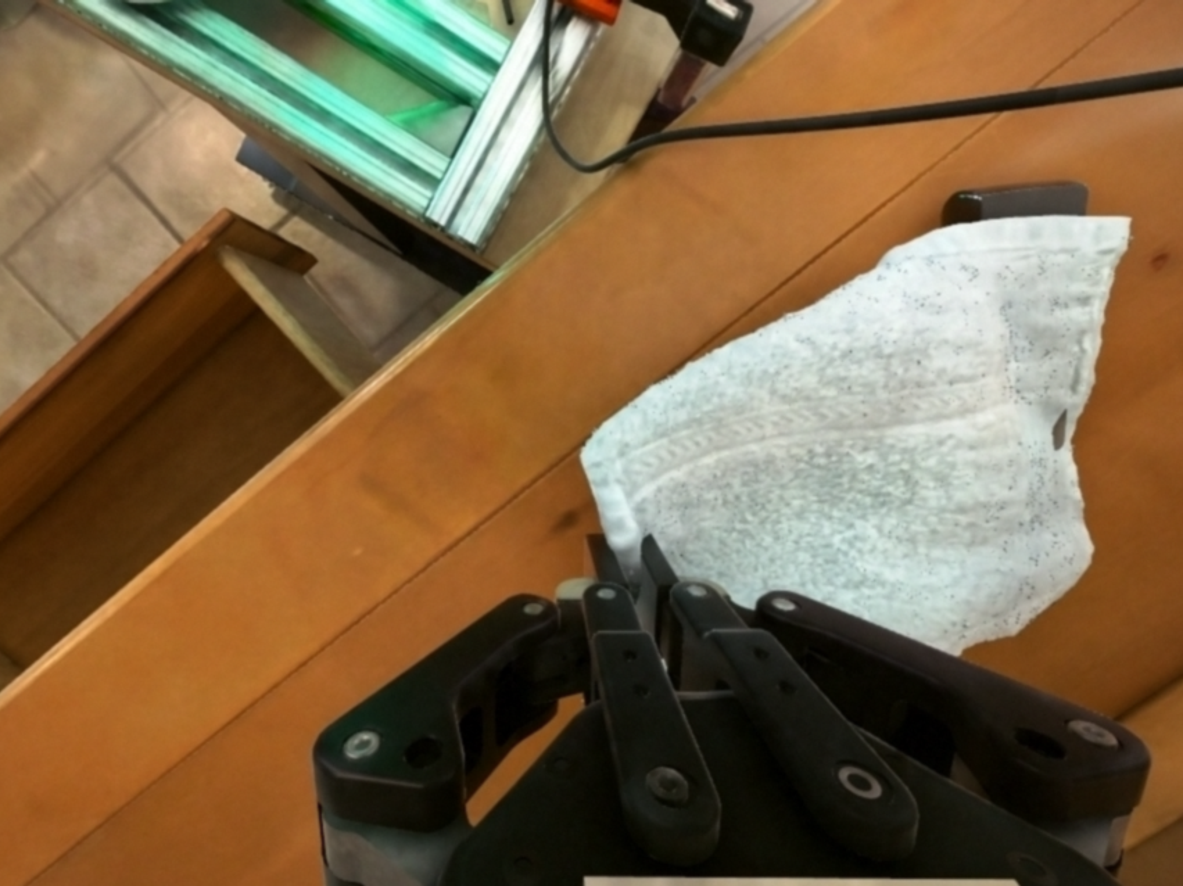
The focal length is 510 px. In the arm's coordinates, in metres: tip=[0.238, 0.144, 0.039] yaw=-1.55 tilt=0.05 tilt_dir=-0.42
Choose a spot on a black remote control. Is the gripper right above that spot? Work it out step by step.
Black remote control: pixel (1031, 200)
Where the gripper would land: (583, 498)
Offset right in the image ≈ 0.170 m
Offset up in the image ≈ 0.125 m
Image right, in the arm's axes = (cos(yaw), sin(yaw)) = (cos(-1.55), sin(-1.55)) = (0.021, -1.000)
Image up, in the arm's axes = (-sin(yaw), cos(yaw)) = (1.000, 0.021)
Move = offset right × image right + offset up × image up = 0.170 × (0.021, -1.000) + 0.125 × (1.000, 0.021) = (0.129, -0.167) m
Target = tip + move = (0.238, 0.144) + (0.129, -0.167) = (0.367, -0.023) m
Length of the move = √(0.129² + (-0.167)²) = 0.211 m
Lined up (within 0.02 m)? 0.211 ≥ 0.02, so no
